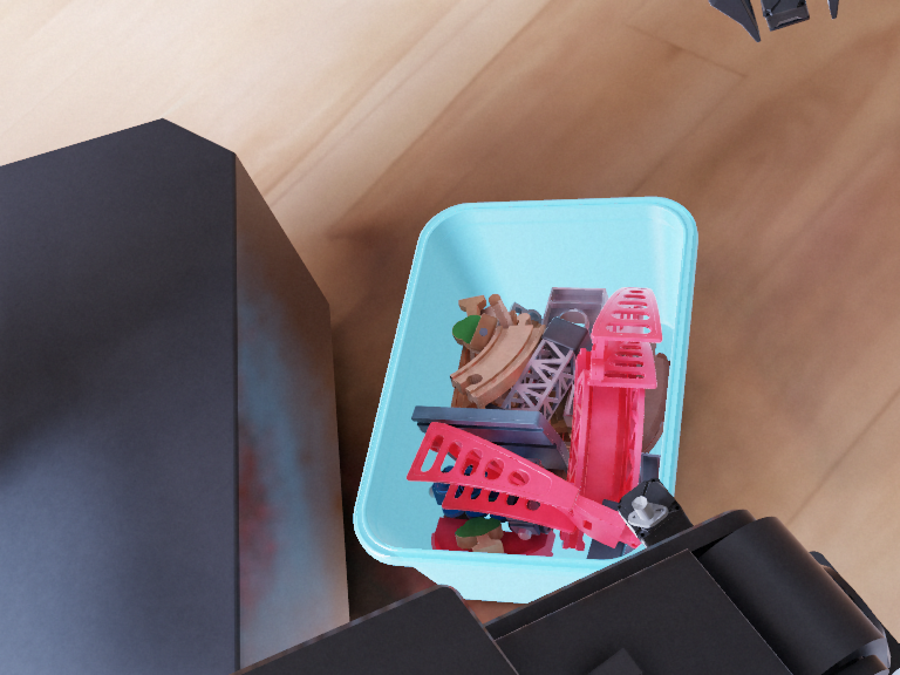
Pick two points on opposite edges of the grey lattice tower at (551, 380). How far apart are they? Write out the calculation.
True size ≈ 3.8 cm
Edge pixels: (528, 362), (565, 391)
Apparent size = √((565 − 528)² + (391 − 362)²) = 47 px
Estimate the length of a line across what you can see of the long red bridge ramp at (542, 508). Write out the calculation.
True size ≈ 16.1 cm
Edge pixels: (417, 453), (617, 541)
Apparent size = √((617 − 417)² + (541 − 453)²) = 219 px
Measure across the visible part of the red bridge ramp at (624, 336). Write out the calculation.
True size ≈ 5.0 cm
Edge pixels: (590, 334), (661, 340)
Apparent size = √((661 − 590)² + (340 − 334)²) = 71 px
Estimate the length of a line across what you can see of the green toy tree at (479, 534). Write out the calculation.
True size ≈ 3.6 cm
Edge pixels: (454, 533), (502, 536)
Apparent size = √((502 − 454)² + (536 − 533)²) = 48 px
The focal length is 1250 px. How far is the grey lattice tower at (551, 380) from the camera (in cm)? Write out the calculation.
Distance = focal length × true size / apparent size = 1250 × 3.8 / 47 = 101.1 cm
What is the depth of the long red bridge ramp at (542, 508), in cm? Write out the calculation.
Distance = focal length × true size / apparent size = 1250 × 16.1 / 219 = 91.9 cm
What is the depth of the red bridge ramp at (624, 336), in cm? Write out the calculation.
Distance = focal length × true size / apparent size = 1250 × 5.0 / 71 = 88.0 cm
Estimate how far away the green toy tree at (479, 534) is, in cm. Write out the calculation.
Distance = focal length × true size / apparent size = 1250 × 3.6 / 48 = 93.8 cm
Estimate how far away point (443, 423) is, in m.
0.93
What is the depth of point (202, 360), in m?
0.85
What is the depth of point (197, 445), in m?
0.81
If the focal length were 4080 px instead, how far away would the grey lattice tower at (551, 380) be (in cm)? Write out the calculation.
Distance = focal length × true size / apparent size = 4080 × 3.8 / 47 = 329.9 cm
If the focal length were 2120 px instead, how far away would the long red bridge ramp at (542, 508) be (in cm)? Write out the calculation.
Distance = focal length × true size / apparent size = 2120 × 16.1 / 219 = 155.9 cm
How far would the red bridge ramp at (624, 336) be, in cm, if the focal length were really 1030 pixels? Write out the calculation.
Distance = focal length × true size / apparent size = 1030 × 5.0 / 71 = 72.5 cm
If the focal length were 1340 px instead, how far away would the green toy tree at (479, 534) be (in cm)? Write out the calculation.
Distance = focal length × true size / apparent size = 1340 × 3.6 / 48 = 100.5 cm
